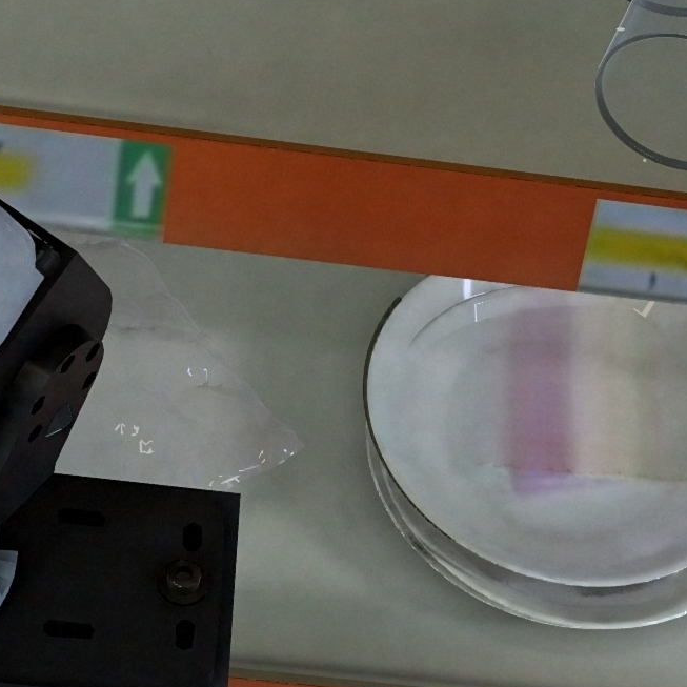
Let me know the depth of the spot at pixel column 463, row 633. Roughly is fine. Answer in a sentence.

The camera is 4 ft from the spot at pixel column 463, row 633.

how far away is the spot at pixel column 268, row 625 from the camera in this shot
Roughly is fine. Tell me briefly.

Roughly 4 ft.

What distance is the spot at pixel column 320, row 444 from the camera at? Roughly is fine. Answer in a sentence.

I'd estimate 4 ft.

